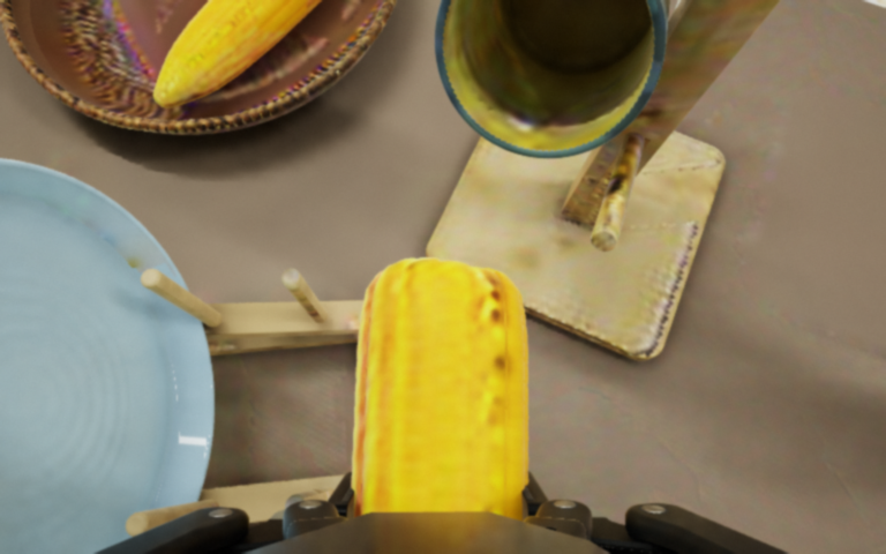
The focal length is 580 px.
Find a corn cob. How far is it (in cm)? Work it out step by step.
Position in the image: (418, 322)
Edge pixels: (355, 386), (528, 390)
Apparent size = sqrt((528 - 355)**2 + (390 - 386)**2) = 173 px
Physical size ~ 4.8 cm
Depth = focal length * physical size / apparent size = 580 * 4.8 / 173 = 16.1 cm
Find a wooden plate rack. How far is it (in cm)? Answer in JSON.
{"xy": [283, 331], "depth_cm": 32.4}
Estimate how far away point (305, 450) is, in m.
0.348
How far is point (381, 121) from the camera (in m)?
0.417
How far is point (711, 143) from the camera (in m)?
0.417
